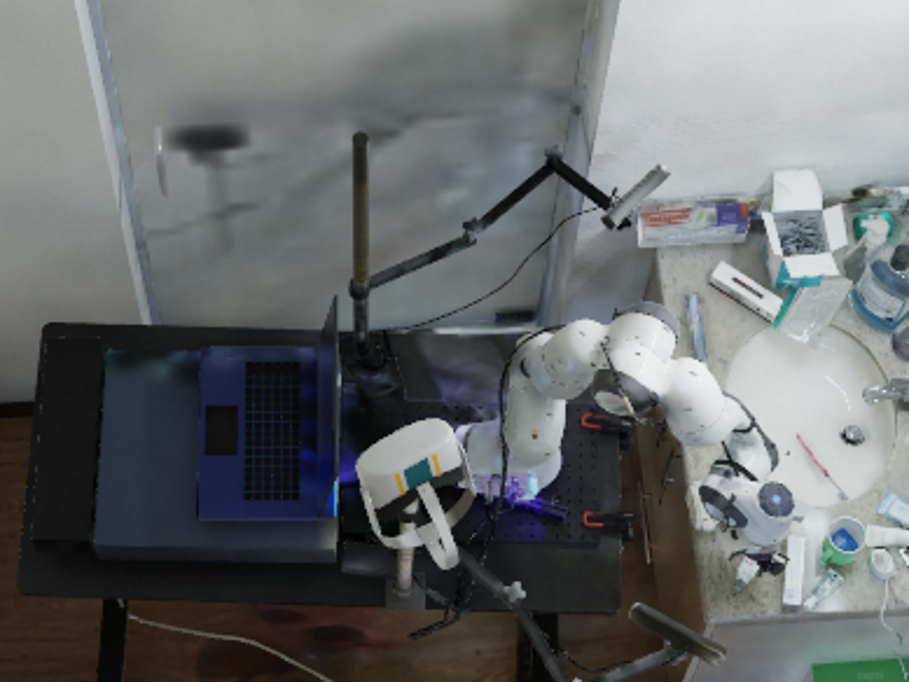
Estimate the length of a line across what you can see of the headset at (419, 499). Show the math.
Physical size ≈ 19.9 cm
Opposite edges: (369, 514), (474, 484)
Apparent size = √((474 − 369)² + (514 − 484)²) = 109 px
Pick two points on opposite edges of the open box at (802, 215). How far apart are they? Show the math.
Physical size ≈ 24.8 cm
Opposite edges: (800, 170), (807, 286)
Apparent size = √((807 − 800)² + (286 − 170)²) = 116 px
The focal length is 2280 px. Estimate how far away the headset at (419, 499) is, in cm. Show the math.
Depth = focal length × physical size / apparent size = 2280 × 19.9 / 109 = 416.3 cm
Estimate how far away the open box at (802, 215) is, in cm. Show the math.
Depth = focal length × physical size / apparent size = 2280 × 24.8 / 116 = 487.4 cm
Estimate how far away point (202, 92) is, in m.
4.589
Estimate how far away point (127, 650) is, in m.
5.396
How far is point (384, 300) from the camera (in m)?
5.527
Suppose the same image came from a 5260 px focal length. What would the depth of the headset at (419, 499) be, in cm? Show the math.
Depth = focal length × physical size / apparent size = 5260 × 19.9 / 109 = 960.3 cm
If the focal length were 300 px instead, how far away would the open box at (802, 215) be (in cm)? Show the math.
Depth = focal length × physical size / apparent size = 300 × 24.8 / 116 = 64.1 cm
